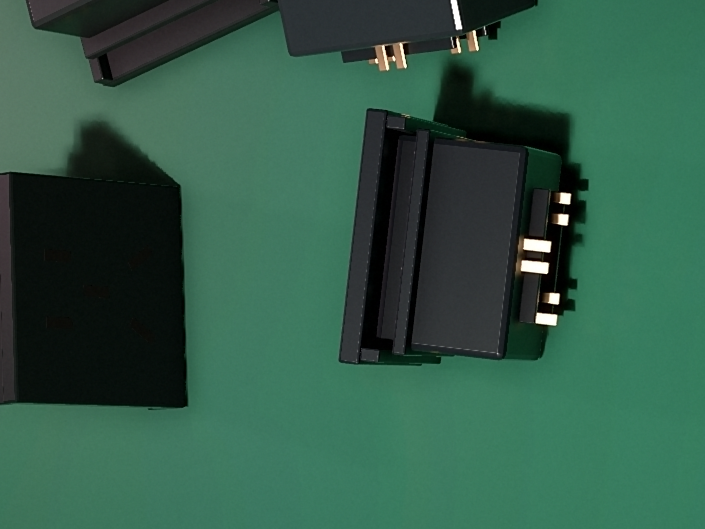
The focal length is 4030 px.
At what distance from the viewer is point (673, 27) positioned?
724 millimetres

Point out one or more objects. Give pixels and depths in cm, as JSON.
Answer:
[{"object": "black block", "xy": [108, 282], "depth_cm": 76.4}]

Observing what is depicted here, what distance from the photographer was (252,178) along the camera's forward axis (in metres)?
0.773

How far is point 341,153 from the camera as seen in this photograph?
0.762 meters

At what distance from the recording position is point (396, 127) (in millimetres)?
706

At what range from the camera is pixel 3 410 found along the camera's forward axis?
0.802 metres

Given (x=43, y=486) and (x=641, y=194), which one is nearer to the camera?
(x=641, y=194)

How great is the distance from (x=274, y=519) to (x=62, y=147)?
90mm

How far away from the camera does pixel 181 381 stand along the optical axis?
77.6 centimetres

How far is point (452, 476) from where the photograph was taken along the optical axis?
0.744m

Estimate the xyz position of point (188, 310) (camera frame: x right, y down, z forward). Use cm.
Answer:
(-3.2, 0.9, 77.9)

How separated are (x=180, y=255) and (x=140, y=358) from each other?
24mm

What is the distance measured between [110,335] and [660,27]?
121mm

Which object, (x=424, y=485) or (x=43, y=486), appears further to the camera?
(x=43, y=486)

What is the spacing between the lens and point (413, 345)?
712mm

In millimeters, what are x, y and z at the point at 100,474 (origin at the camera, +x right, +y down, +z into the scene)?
(-49, 41, 788)

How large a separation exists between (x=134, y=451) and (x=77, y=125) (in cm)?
6.6
